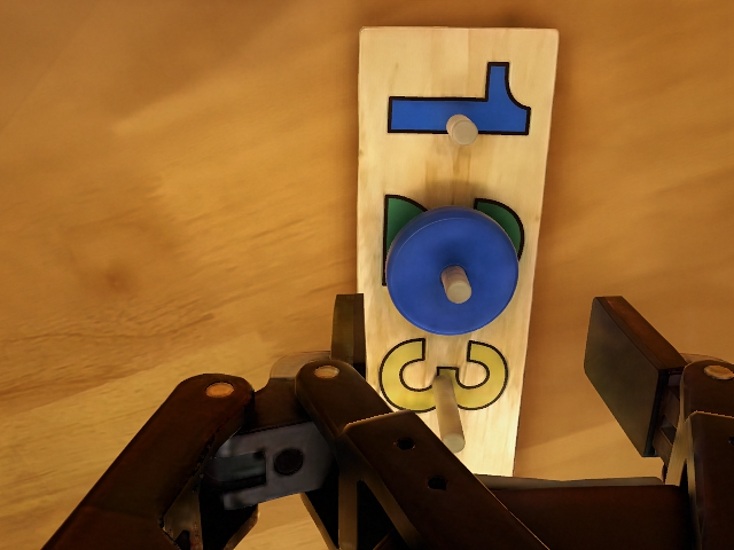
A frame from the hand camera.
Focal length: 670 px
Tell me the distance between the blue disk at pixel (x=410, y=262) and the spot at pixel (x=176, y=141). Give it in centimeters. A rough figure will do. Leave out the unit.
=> 8
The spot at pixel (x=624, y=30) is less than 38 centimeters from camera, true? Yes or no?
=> Yes.
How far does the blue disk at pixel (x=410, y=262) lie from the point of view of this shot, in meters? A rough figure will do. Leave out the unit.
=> 0.19
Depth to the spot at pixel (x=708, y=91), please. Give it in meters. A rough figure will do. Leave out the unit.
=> 0.19
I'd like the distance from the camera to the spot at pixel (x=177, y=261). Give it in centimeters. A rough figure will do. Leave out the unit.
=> 21
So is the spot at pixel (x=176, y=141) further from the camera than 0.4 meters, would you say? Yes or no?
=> No.
